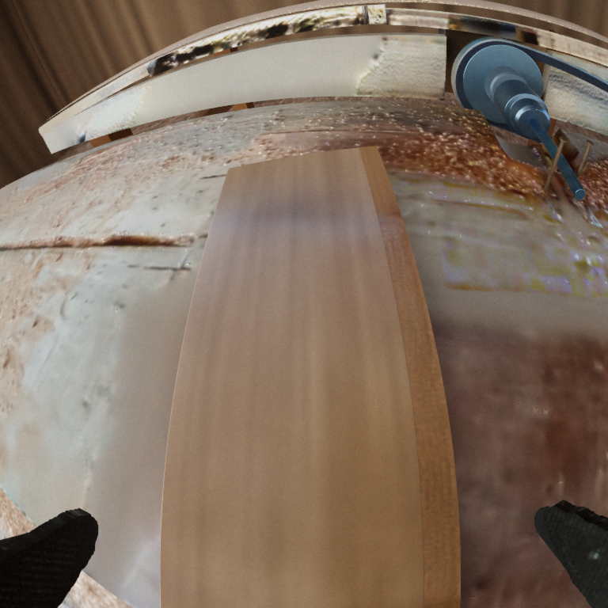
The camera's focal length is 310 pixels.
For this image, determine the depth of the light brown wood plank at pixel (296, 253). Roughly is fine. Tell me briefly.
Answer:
11 centimeters from the camera.
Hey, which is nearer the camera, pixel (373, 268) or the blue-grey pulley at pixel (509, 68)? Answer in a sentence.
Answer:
It's pixel (373, 268).
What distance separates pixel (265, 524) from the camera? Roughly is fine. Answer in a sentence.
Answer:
It's 7 centimeters away.
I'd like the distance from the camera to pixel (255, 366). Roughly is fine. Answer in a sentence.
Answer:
It's about 9 centimeters away.
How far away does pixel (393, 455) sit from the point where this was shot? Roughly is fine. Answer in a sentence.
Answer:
Its depth is about 7 centimeters.
